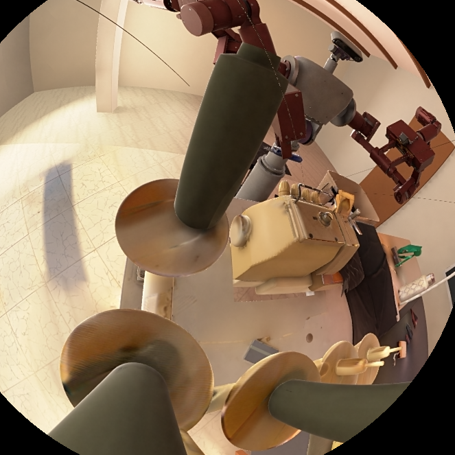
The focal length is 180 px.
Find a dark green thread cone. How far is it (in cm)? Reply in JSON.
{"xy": [216, 158], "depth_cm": 11.7}
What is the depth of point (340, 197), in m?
0.31
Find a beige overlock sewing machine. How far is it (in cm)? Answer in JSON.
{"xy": [298, 228], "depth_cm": 27.2}
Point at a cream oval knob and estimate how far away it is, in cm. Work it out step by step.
Position in the image: (238, 239)
Edges: (240, 214), (240, 247)
Size in the image = 247 - 214 = 33 px
Physical size ≈ 6.4 cm
Distance from the camera = focal length * physical size / size in the image = 180 * 6.4 / 33 = 34.9 cm
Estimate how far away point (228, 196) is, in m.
0.15
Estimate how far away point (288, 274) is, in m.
0.36
